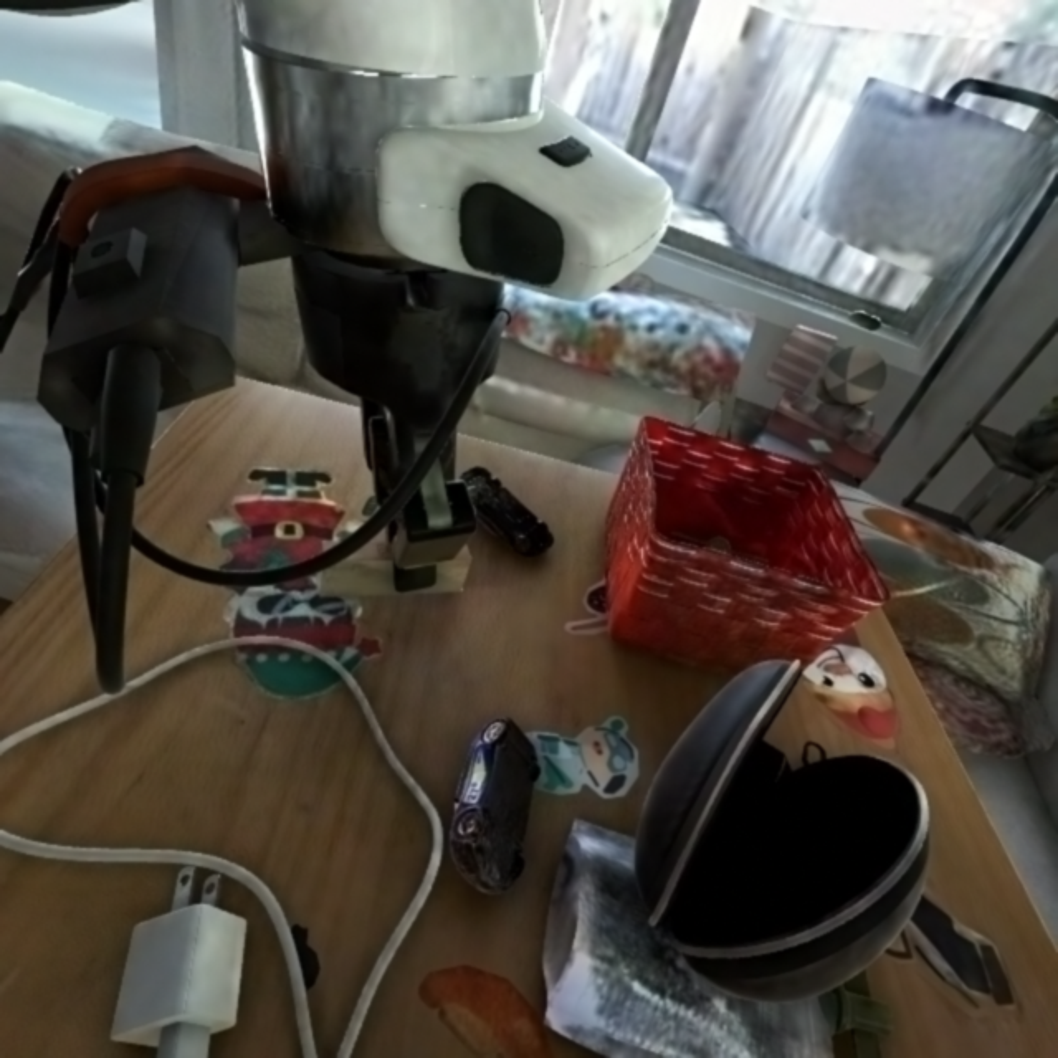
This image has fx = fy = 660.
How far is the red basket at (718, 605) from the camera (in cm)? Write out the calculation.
Real size ≈ 16.5 cm
Opposite edges: (605, 521), (882, 603)
Apparent size = √((882 - 605)² + (603 - 521)²) = 289 px
Depth = focal length × real size / apparent size = 660 × 16.5 / 289 = 37.7 cm
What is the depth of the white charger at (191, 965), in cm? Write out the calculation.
Real size ≈ 3.3 cm
Opposite edges: (129, 951), (241, 976)
Apparent size = √((241 - 129)² + (976 - 951)²) = 115 px
Depth = focal length × real size / apparent size = 660 × 3.3 / 115 = 18.9 cm
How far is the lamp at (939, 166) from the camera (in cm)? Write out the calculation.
Real size ≈ 33.8 cm
Opposite edges: (848, 119), (1012, 203)
Apparent size = √((1012 - 848)² + (203 - 119)²) = 184 px
Depth = focal length × real size / apparent size = 660 × 33.8 / 184 = 121.2 cm
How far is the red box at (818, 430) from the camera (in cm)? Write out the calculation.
Real size ≈ 28.9 cm
Opposite edges: (773, 408), (879, 461)
Apparent size = √((879 - 773)² + (461 - 408)²) = 119 px
Depth = focal length × real size / apparent size = 660 × 28.9 / 119 = 160.3 cm
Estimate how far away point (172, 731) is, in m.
0.27
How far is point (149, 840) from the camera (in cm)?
24.0
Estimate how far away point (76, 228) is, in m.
0.21
